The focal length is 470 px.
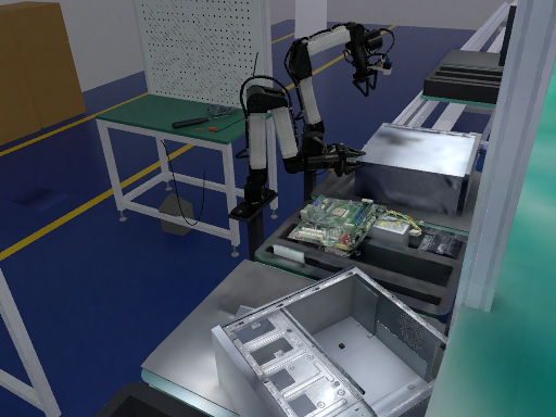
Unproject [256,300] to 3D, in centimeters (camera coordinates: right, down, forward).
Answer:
(-5.7, 24.5, 126.8)

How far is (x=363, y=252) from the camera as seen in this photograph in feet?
4.97

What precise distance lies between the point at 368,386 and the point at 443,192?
30.98 inches

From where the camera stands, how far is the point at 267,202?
1684mm

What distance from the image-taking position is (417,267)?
143.9 cm

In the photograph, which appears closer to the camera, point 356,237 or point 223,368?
point 223,368

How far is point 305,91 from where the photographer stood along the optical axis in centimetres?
185.1

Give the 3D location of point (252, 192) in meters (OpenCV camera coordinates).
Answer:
(-0.087, -0.054, 1.621)

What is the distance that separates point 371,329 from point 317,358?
10.79 inches

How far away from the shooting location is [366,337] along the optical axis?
3.726ft

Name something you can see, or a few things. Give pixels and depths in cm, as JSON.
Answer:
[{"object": "green motherboard", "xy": [341, 228], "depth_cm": 151.9}, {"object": "black computer component", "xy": [447, 249], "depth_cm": 144.6}, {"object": "silver power supply", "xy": [401, 234], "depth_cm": 146.7}, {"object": "grey case side panel", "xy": [394, 143], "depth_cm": 173.2}, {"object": "silver computer case", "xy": [443, 196], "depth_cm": 157.7}]

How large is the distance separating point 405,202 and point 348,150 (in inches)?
10.96

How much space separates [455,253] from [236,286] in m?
0.67

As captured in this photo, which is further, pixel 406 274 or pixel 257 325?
pixel 406 274

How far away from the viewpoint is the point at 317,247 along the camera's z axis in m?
1.52

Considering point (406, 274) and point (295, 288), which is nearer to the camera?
point (295, 288)

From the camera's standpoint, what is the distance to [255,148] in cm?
154.8

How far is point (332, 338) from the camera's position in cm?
113.6
